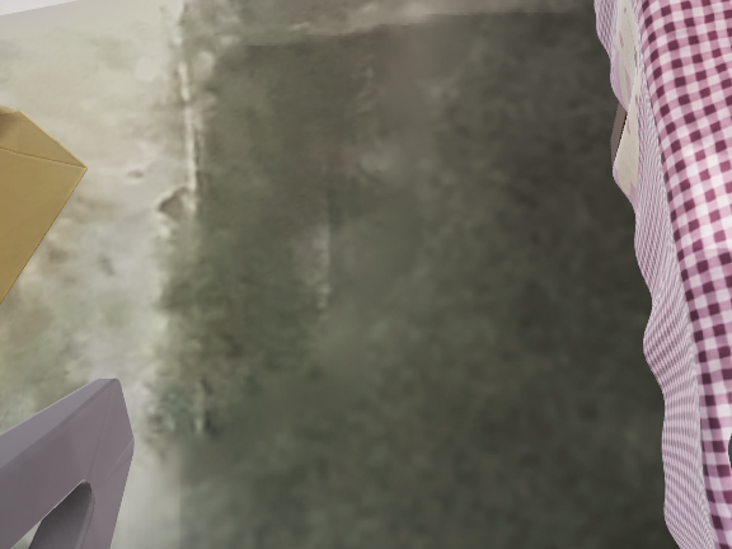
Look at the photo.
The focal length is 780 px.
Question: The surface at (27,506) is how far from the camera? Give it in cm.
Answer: The depth is 8.9 centimetres.

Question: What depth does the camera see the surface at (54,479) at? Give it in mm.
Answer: That's 95 millimetres.

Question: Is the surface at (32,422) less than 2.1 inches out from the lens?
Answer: no

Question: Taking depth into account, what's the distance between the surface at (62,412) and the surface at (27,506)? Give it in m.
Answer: Around 0.013 metres, point to point.

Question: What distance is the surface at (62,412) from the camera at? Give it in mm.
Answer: It's about 100 millimetres away.

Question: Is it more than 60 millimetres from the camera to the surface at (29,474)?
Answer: yes

